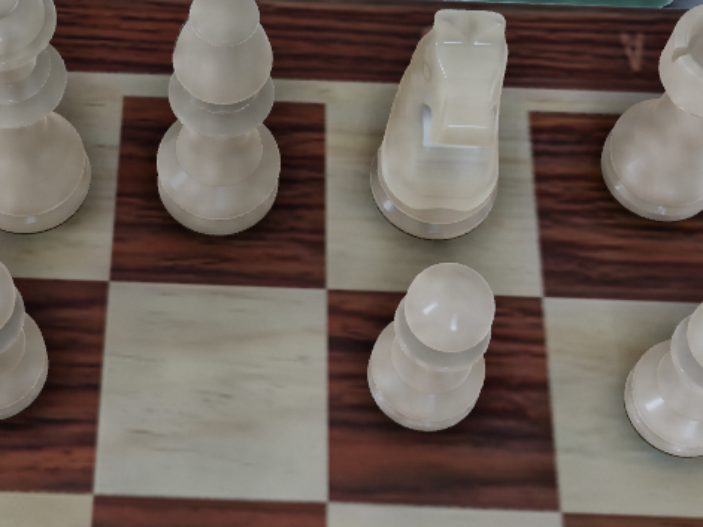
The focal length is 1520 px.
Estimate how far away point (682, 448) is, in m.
0.199
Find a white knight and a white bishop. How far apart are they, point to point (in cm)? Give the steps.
White knight: at (426, 176), depth ≈ 20.5 cm
White bishop: at (212, 150), depth ≈ 20.4 cm
Gap across the image ≈ 2.9 cm
Depth gap = 20.5 − 20.4 = 0.1 cm
Distance = √(gap across the image² + depth gap²) = √(2.9² + 0.1²) = 2.9 cm
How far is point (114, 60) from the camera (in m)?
0.231
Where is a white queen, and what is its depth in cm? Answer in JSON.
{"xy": [9, 54], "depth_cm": 18.2}
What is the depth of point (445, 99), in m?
0.192
